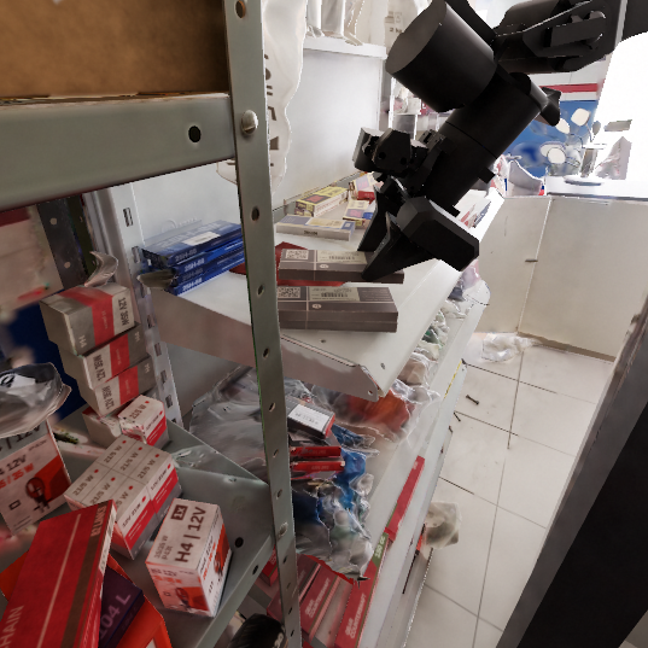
Prompt: Depth estimate for point x=509, y=632, please.
Response: 131 cm

Prompt: Which is nearer in depth, point x=635, y=552 or point x=17, y=611?
Response: Point x=17, y=611

Prompt: Point x=559, y=641 is less than 200 cm from camera, true? (Y/N)
Response: Y

Prompt: Along the viewing direction, how far away is the brown box at pixel x=336, y=268?
Response: 37 cm

Prompt: Distance between point x=509, y=632 and the brown box at pixel x=336, y=268 please
Response: 138 cm

